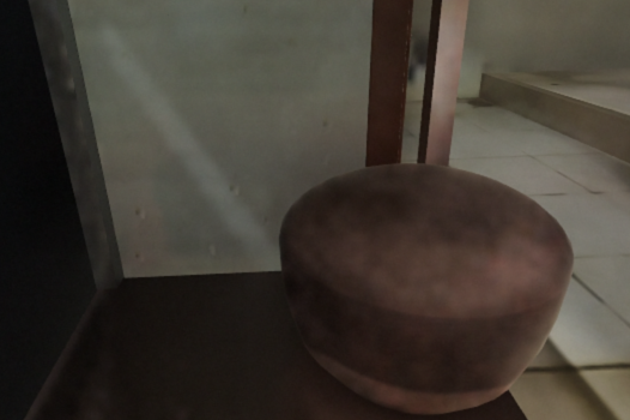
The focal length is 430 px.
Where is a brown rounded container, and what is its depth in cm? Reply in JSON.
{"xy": [476, 283], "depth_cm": 25.4}
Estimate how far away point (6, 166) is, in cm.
49.4
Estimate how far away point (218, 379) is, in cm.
36.6
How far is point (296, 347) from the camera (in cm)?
39.6
